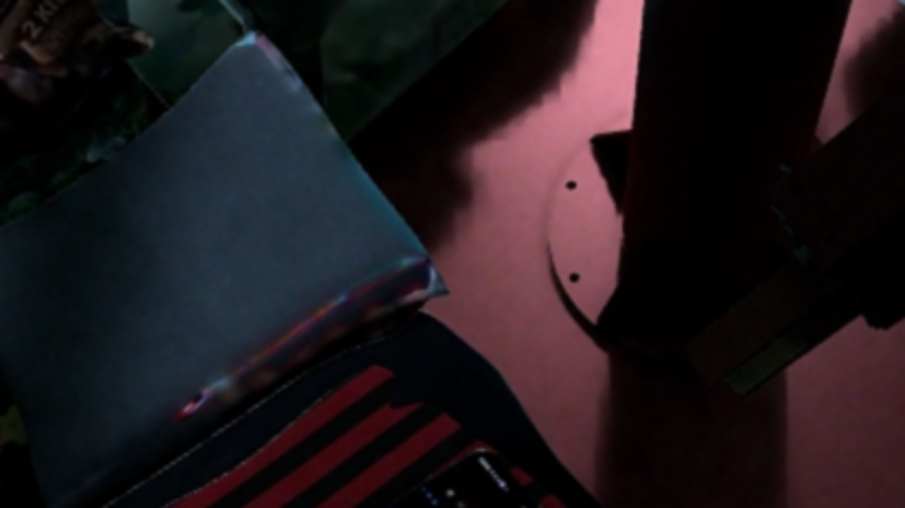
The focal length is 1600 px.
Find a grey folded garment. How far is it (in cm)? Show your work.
Location: (246, 255)
Edges: (13, 397), (354, 159)
Size in pixels = sqrt((354 - 13)**2 + (397 - 159)**2) = 416 px
True size ~ 25.2 cm
Distance from the camera = focal length * true size / size in pixels = 1600 * 25.2 / 416 = 96.9 cm
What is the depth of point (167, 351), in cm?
93.8
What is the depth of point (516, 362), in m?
1.28
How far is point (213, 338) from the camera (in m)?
0.94
